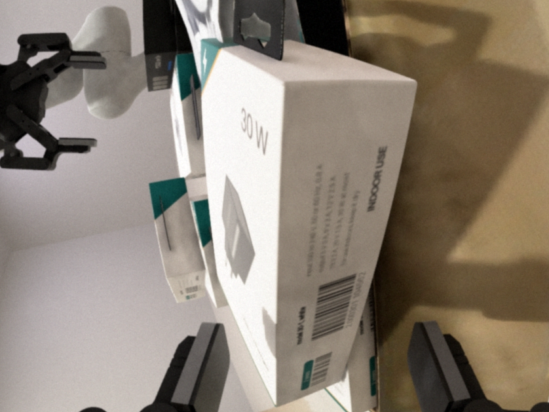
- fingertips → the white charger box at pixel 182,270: 20.8 cm
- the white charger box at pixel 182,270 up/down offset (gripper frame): 7.2 cm down
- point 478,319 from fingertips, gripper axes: 7.2 cm right / 1.0 cm down / 1.8 cm forward
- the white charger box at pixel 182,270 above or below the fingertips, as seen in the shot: above
